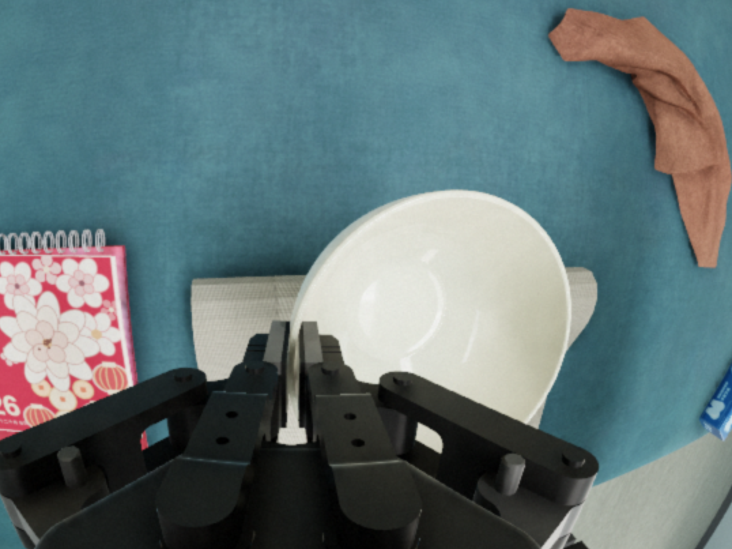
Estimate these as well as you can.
what in-plane offset gets the end effector aligned with the reddish-brown cloth near 666,87 in the wrist cam view
32.5cm right / 15.8cm up
What's the along-axis gap between the gripper tips and the reddish-brown cloth near 666,87?
approximately 16.5cm
